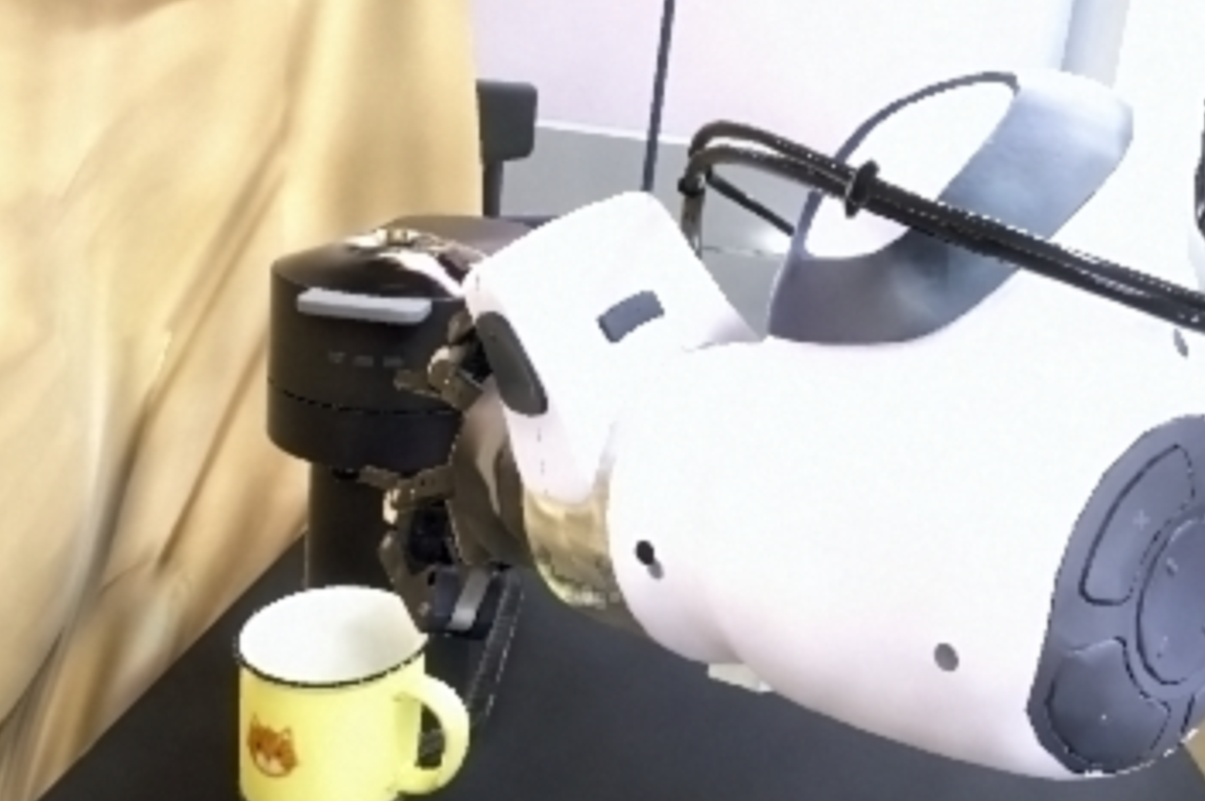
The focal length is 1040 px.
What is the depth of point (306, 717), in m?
0.492
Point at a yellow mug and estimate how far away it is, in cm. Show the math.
Pixel: (296, 761)
Edges: (240, 711), (458, 700)
Size in pixels = √((458 - 240)² + (711 - 700)²) = 218 px
Physical size ≈ 10.4 cm
Depth = focal length · physical size / size in pixels = 1040 · 10.4 / 218 = 49.6 cm
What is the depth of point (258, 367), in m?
1.068
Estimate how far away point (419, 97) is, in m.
1.084
